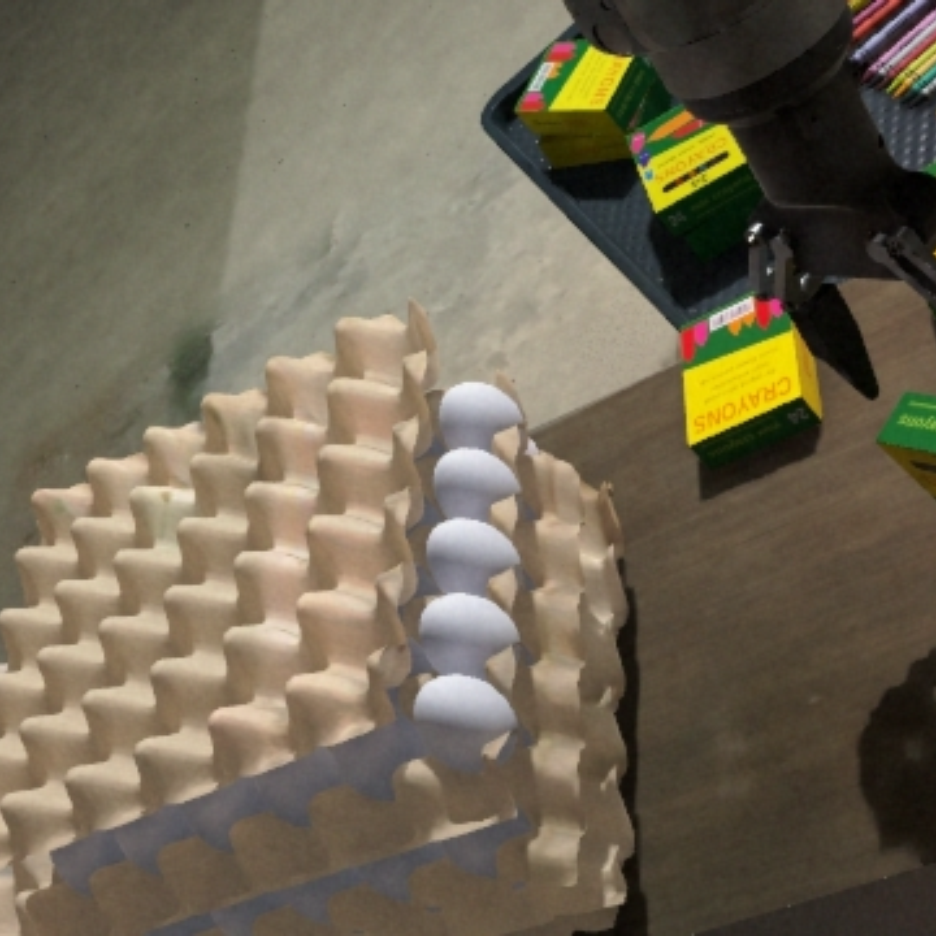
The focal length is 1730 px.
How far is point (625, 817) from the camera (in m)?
0.838
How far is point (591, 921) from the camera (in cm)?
82.1
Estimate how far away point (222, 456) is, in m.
0.949
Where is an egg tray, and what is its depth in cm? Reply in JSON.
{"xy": [258, 659], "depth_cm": 82.4}
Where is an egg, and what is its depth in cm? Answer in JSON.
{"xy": [471, 711], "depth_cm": 75.6}
